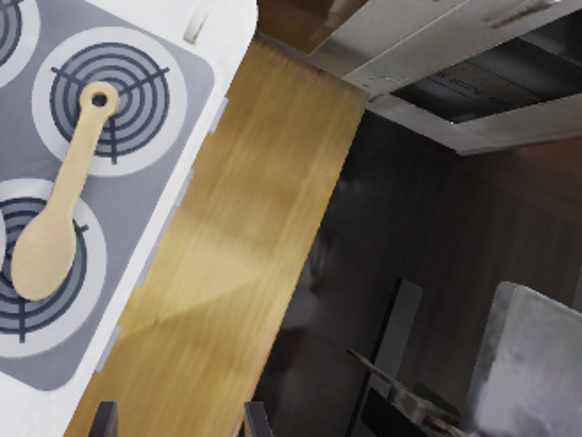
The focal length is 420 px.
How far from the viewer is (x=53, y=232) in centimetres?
27.1

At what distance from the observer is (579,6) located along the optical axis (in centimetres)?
66.2

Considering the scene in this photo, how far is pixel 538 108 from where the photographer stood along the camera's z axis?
0.994 m

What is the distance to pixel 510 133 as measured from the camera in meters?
1.154

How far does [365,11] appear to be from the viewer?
2.633 feet

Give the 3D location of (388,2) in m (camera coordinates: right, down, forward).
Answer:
(0.169, -0.408, 0.758)

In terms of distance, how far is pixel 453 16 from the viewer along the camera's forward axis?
2.475ft

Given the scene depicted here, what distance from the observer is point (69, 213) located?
0.898ft

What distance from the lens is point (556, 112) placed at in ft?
3.241

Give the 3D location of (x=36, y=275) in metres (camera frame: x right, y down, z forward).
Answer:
(-0.176, 0.036, 0.272)
